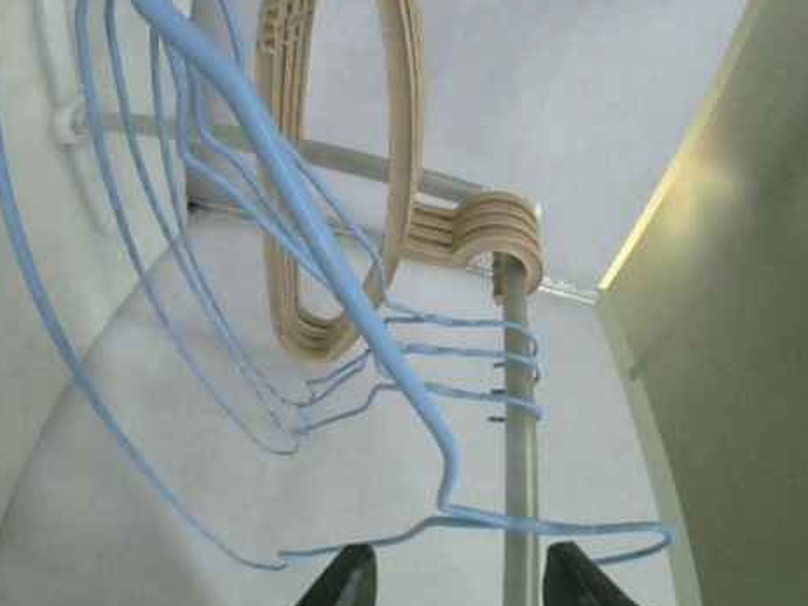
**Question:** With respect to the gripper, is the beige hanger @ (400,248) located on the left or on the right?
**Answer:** Left

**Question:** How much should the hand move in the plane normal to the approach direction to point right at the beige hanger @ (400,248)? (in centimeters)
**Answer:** Left: 4.0 cm; up: 12.4 cm

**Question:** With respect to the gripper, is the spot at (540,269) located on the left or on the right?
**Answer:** Right

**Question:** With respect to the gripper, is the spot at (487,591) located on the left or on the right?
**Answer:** Right

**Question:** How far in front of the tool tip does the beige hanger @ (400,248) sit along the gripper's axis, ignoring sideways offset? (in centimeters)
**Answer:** 21.7 cm

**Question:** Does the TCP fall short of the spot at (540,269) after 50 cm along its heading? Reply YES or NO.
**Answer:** NO

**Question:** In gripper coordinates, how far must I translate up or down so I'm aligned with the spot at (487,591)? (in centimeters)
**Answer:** Down: 24.6 cm

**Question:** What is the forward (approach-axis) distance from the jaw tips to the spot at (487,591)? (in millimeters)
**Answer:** 345 mm

